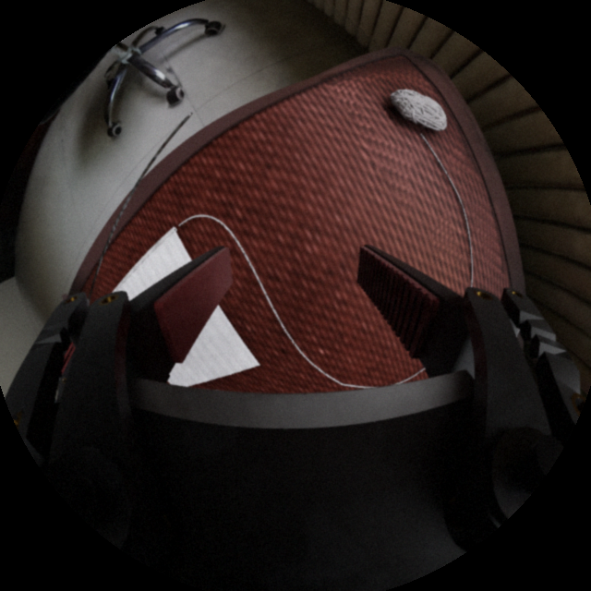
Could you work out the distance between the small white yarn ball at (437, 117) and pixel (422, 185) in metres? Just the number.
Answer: 0.066
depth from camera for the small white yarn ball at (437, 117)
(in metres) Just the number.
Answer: 0.103
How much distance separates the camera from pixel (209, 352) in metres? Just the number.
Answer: 0.227
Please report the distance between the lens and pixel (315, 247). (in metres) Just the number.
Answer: 0.178
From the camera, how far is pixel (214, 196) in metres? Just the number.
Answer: 0.169
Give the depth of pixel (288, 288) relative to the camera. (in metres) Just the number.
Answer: 0.194
